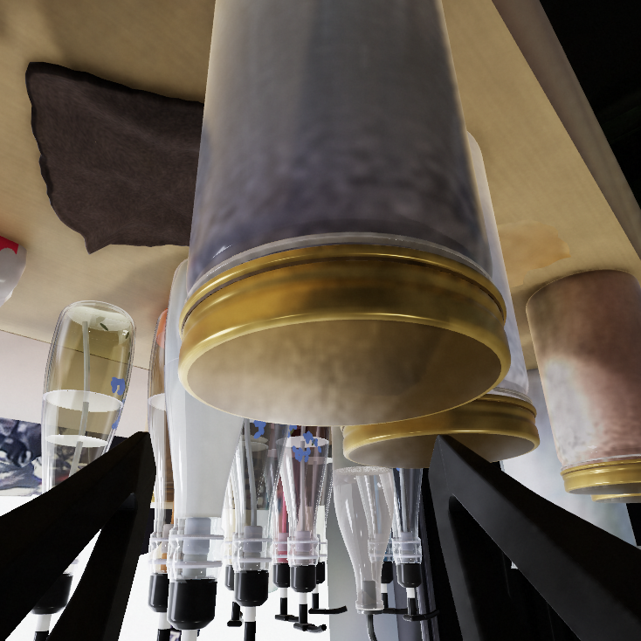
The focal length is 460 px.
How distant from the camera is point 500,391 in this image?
0.19m

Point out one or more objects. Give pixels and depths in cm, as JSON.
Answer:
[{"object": "dark brown cloth", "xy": [149, 148], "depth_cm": 26.8}, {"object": "pinkish brown jar", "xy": [638, 403], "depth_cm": 33.7}]

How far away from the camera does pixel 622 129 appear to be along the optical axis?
4.327 feet

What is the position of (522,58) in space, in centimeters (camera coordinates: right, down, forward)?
(9.5, -12.2, 23.2)

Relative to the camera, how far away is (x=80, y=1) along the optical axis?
0.20 metres

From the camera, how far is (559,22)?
1.24 m

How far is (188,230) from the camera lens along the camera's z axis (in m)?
0.33

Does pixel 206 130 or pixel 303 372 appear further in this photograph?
pixel 206 130

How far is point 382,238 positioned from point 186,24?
0.18m

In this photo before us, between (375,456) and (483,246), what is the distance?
0.422ft

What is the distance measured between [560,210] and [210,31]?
24.8 cm

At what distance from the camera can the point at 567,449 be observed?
35.9 centimetres

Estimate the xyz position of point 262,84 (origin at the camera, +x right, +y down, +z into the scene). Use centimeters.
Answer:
(-1.5, -6.0, 12.3)

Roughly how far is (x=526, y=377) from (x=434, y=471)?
0.369 ft

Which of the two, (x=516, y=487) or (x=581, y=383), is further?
(x=581, y=383)

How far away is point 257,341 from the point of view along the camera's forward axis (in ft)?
0.32

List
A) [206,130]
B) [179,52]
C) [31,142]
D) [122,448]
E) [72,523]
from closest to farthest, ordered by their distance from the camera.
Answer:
[72,523] < [122,448] < [206,130] < [179,52] < [31,142]

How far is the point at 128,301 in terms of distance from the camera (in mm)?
421
